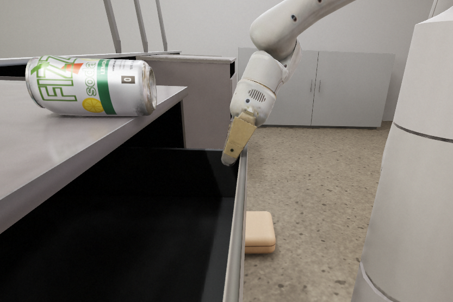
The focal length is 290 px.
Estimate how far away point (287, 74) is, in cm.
57.9
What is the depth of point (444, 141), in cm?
28.2
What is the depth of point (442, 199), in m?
0.297
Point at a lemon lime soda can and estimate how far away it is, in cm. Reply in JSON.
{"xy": [101, 90], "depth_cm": 31.0}
